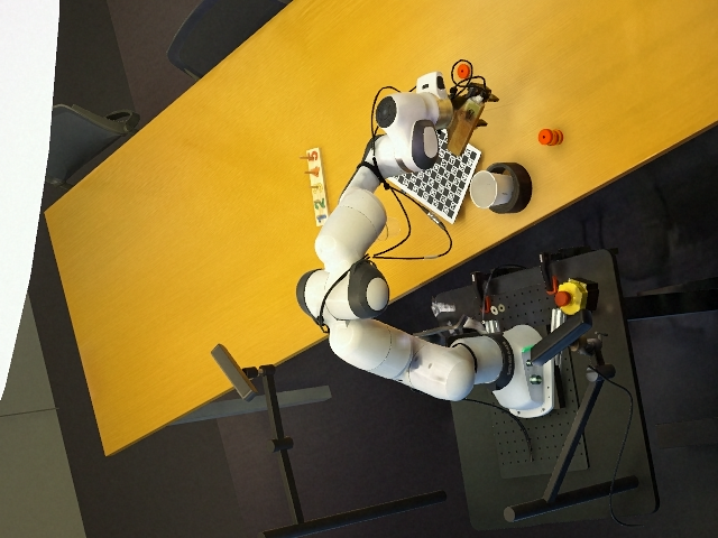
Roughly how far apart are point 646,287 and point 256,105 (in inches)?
51.92

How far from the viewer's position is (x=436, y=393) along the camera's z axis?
3196 millimetres

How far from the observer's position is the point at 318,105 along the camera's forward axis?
4007mm

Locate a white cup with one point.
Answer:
[498, 184]

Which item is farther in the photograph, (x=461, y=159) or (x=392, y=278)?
(x=392, y=278)

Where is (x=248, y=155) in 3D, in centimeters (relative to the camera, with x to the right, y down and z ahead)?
(-32.5, -33.5, 425.2)

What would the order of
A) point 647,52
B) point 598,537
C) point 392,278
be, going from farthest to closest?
1. point 598,537
2. point 392,278
3. point 647,52

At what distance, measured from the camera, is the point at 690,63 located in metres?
3.094

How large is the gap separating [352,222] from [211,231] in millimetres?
1447

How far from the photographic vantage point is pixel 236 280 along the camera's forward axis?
4333mm

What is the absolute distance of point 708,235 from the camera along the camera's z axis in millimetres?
4264

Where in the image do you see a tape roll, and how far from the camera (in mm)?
(524, 197), 3433 mm

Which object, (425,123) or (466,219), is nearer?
(425,123)

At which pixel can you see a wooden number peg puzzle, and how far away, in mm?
[320,192], 4004 mm

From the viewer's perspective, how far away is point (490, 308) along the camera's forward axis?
3620 mm

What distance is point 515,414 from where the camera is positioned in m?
3.514

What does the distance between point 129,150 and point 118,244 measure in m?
0.322

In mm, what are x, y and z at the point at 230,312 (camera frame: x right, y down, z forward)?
(-388, 131, 4363)

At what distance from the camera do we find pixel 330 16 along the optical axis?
12.947ft

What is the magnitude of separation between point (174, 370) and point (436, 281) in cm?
104.3
